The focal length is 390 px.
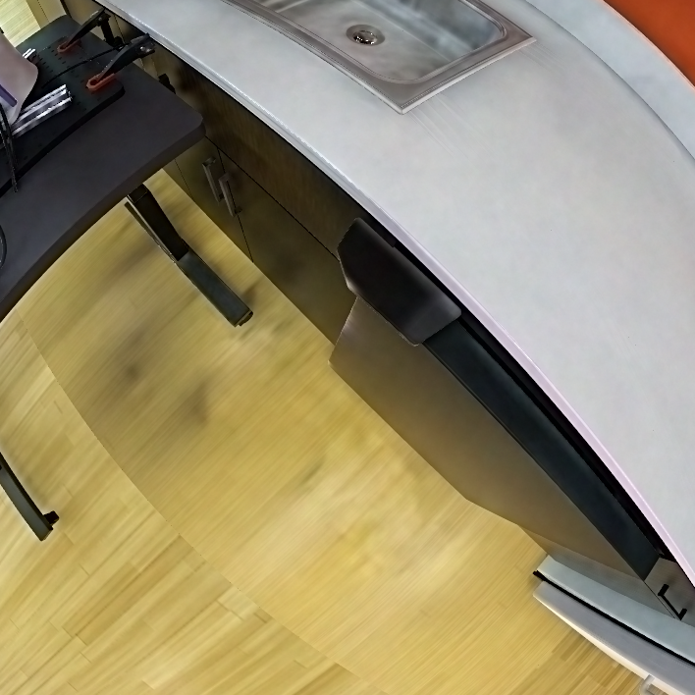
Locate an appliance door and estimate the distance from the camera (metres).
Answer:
[527,487], 0.505 metres

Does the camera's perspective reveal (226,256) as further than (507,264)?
Yes

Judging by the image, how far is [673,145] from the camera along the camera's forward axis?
0.462 metres

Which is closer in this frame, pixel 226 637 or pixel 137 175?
pixel 137 175

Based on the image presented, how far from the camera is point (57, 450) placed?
1054 mm

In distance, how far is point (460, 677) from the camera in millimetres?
1061

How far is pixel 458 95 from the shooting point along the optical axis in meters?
0.407

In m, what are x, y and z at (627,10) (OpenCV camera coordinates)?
(0.479, -0.582, 0.365)

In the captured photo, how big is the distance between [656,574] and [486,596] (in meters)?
0.819

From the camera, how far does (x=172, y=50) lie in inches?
15.73

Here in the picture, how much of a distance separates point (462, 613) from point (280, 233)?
1322 mm

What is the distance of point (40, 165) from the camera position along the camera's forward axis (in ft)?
1.190

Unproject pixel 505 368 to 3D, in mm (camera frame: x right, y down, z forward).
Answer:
(180, 25, 421)

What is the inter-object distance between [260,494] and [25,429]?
2.964ft

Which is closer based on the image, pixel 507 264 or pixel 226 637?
pixel 507 264

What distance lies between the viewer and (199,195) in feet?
3.262

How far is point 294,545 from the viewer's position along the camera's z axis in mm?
1101

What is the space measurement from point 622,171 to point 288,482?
112.8 cm
